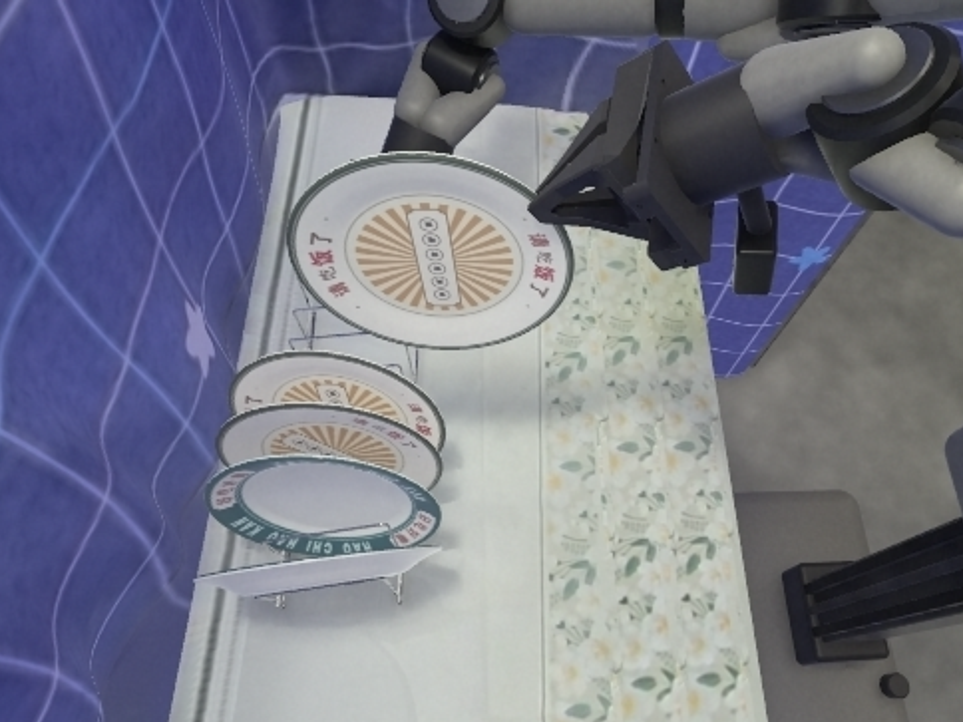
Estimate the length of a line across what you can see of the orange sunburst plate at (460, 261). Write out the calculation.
True size ≈ 17.8 cm
Opposite edges: (288, 250), (573, 250)
Apparent size = 573 − 288 = 285 px
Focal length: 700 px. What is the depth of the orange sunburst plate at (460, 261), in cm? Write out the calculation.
Distance from the camera = focal length × true size ÷ apparent size = 700 × 17.8 ÷ 285 = 43.7 cm
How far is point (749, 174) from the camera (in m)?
0.328
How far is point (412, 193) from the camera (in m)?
0.407
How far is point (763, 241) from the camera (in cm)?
39.5
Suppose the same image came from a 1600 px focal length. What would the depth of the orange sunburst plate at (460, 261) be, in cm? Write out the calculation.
Distance from the camera = focal length × true size ÷ apparent size = 1600 × 17.8 ÷ 285 = 99.9 cm
